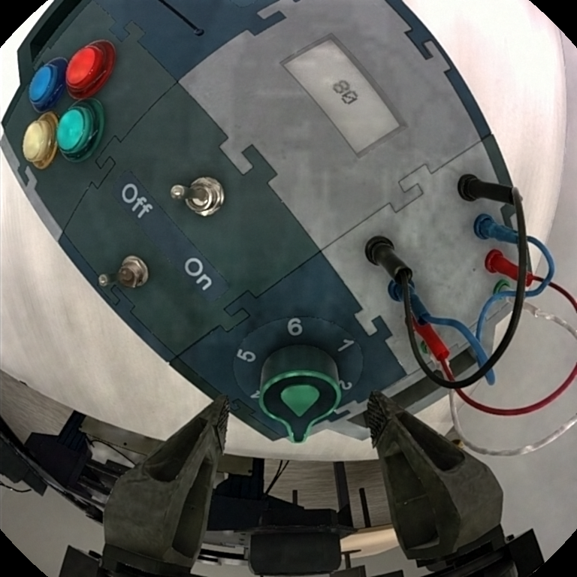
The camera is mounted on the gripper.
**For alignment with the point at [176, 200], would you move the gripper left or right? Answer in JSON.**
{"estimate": "left"}

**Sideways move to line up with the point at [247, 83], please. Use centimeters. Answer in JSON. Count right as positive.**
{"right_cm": -2.2}

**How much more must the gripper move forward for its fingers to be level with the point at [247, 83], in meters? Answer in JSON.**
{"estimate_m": 0.030}

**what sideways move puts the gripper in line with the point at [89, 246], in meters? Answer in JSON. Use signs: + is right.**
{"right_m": -0.111}

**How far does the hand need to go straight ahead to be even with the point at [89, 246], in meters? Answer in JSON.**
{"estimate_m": 0.028}

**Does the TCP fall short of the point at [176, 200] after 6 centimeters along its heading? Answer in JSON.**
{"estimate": false}

